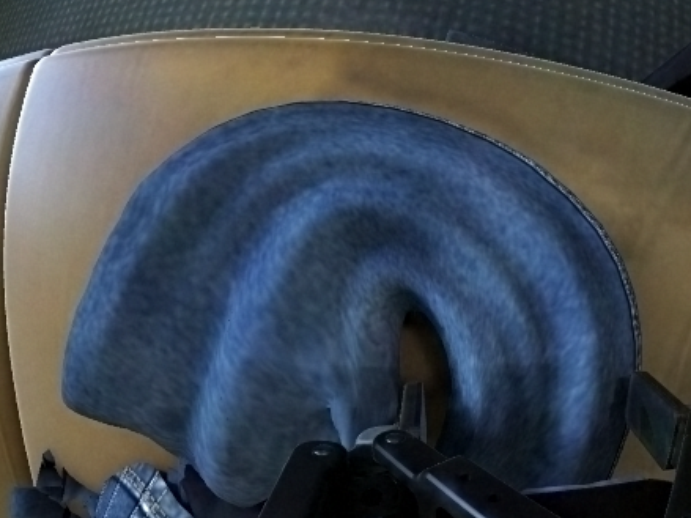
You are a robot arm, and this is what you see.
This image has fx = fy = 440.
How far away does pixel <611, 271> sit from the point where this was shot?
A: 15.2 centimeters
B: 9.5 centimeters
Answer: A
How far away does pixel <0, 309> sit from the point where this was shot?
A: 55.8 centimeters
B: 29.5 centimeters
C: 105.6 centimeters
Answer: B
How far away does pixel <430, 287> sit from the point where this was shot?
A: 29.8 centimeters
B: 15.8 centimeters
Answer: B
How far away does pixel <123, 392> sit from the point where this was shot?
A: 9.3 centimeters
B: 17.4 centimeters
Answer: B
